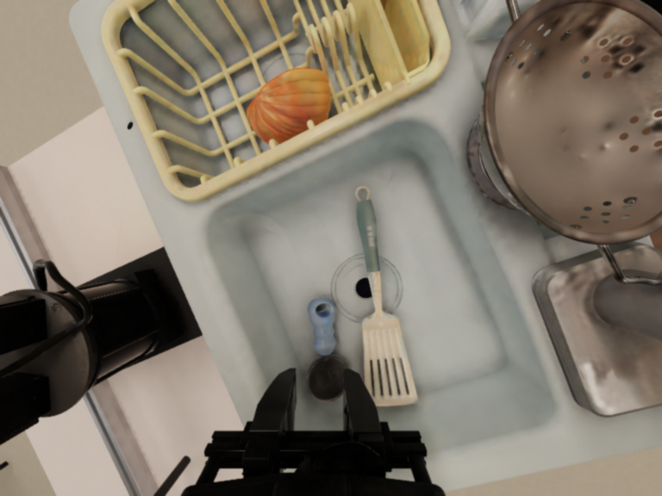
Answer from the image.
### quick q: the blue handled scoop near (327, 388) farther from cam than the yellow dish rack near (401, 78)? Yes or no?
Yes

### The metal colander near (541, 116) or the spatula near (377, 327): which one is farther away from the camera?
The spatula

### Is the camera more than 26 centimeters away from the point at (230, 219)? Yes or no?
No

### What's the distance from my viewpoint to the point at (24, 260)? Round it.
32 centimeters

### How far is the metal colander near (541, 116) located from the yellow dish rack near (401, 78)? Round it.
8 centimeters

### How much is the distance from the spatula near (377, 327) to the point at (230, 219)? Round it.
15 centimeters

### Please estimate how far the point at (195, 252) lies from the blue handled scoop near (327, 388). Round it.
16 centimeters

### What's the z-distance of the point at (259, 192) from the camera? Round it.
17 centimeters

